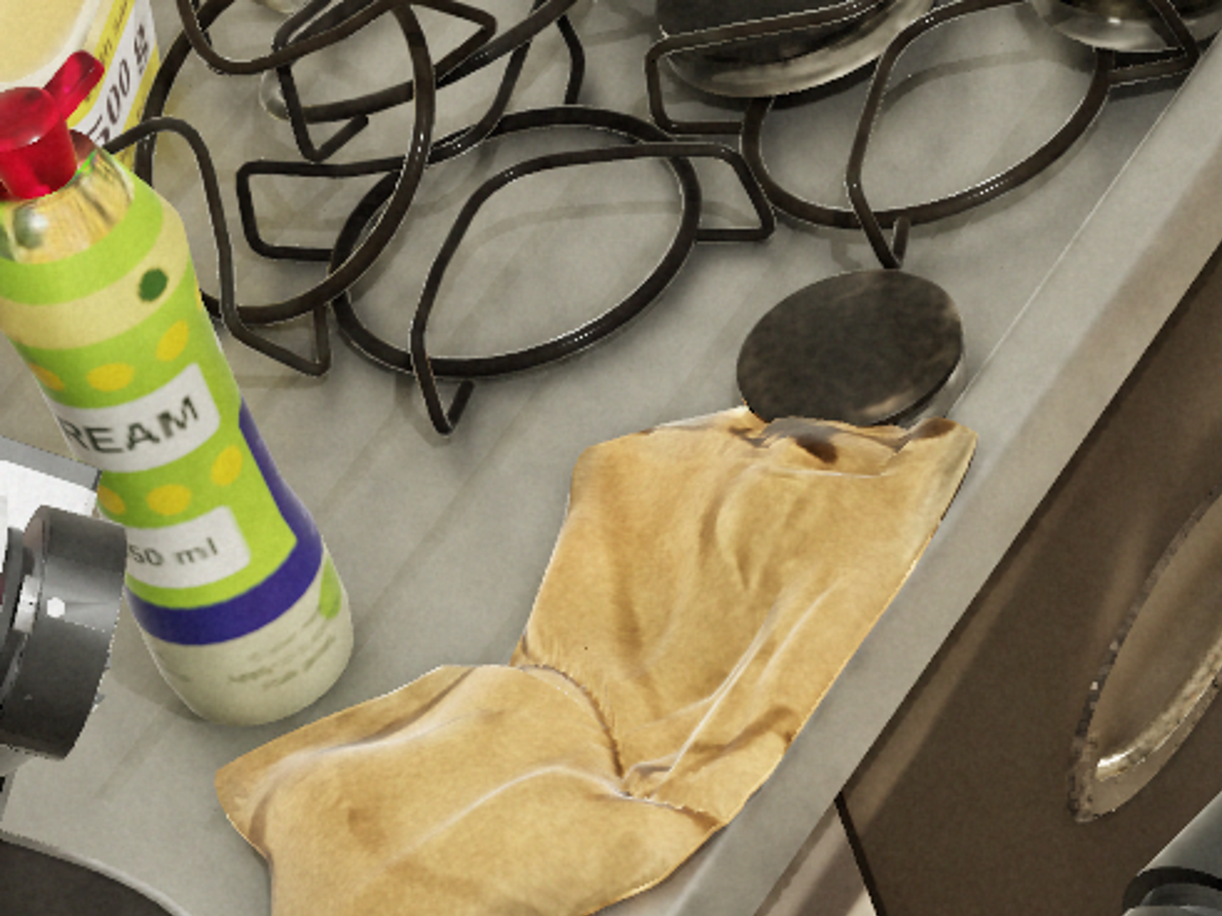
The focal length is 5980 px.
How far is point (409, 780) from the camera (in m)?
1.89
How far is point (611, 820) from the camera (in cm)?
185.9
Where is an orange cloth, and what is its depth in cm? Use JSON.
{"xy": [710, 551], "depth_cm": 195.1}
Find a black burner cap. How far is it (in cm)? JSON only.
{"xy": [857, 359], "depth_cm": 199.2}
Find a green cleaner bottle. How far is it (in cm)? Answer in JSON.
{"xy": [73, 299], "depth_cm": 183.9}
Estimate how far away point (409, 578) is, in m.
2.01
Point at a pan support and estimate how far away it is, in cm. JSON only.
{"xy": [421, 364], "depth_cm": 202.1}
